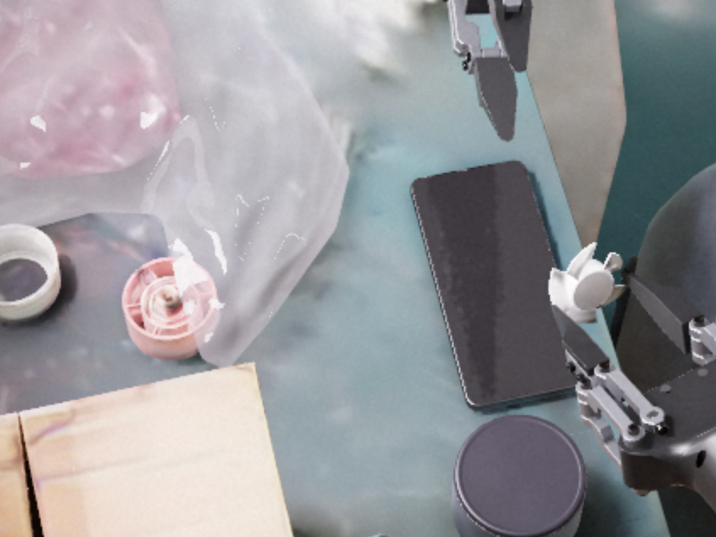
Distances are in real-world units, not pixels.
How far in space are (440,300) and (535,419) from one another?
4.75 inches

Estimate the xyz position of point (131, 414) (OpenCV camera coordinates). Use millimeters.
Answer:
(-109, 70, 986)

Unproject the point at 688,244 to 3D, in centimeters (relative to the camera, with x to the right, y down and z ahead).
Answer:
(27.4, -2.0, 167.6)

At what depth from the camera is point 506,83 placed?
3.688 feet

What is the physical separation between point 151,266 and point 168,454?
0.251 metres

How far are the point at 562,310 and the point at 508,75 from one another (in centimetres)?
18.6

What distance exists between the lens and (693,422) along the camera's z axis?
912 millimetres

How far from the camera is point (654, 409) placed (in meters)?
0.915

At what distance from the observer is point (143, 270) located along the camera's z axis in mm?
1206

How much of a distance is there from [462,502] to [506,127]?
0.205m

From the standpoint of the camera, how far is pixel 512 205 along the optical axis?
4.084ft

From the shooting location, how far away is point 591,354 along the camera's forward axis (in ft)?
3.153

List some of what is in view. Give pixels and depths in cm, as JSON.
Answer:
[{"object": "black phone", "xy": [459, 222], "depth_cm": 124.0}, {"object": "small white finned wheel", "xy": [598, 283], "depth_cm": 100.2}, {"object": "clear plastic bag", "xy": [173, 97], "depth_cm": 122.4}]

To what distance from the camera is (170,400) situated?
0.988m

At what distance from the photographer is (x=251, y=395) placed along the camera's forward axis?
0.988 m
